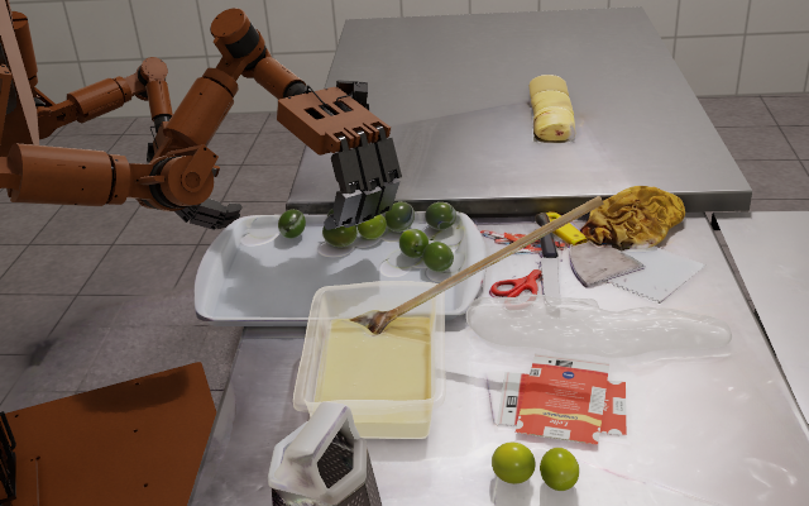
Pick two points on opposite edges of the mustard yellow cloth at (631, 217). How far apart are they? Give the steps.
True span ≈ 16.1 cm
Edges: (589, 217), (683, 217)
Span in the image = 683 − 589 = 94 px
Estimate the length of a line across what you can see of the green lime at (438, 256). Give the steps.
True span ≈ 5.1 cm
Edges: (422, 256), (453, 256)
Span in the image = 453 − 422 = 31 px
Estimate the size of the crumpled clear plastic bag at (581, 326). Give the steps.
True span ≈ 36.8 cm
Edges: (466, 317), (731, 339)
Span in the image = √((731 − 466)² + (339 − 317)²) = 266 px
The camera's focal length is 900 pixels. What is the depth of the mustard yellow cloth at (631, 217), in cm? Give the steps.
Distance from the camera = focal length × true span / span in the image = 900 × 16.1 / 94 = 154.1 cm
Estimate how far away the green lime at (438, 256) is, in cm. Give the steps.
Distance from the camera = focal length × true span / span in the image = 900 × 5.1 / 31 = 148.1 cm
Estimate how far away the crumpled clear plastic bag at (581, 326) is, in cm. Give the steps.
Distance from the camera = focal length × true span / span in the image = 900 × 36.8 / 266 = 124.5 cm
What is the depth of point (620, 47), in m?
2.198
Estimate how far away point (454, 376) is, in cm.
124.7
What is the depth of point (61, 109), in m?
2.042
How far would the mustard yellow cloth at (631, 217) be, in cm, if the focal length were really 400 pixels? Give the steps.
Distance from the camera = focal length × true span / span in the image = 400 × 16.1 / 94 = 68.5 cm
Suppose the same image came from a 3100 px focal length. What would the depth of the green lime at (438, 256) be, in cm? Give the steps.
Distance from the camera = focal length × true span / span in the image = 3100 × 5.1 / 31 = 510.0 cm
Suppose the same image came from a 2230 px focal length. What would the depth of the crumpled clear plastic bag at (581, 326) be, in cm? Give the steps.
Distance from the camera = focal length × true span / span in the image = 2230 × 36.8 / 266 = 308.5 cm
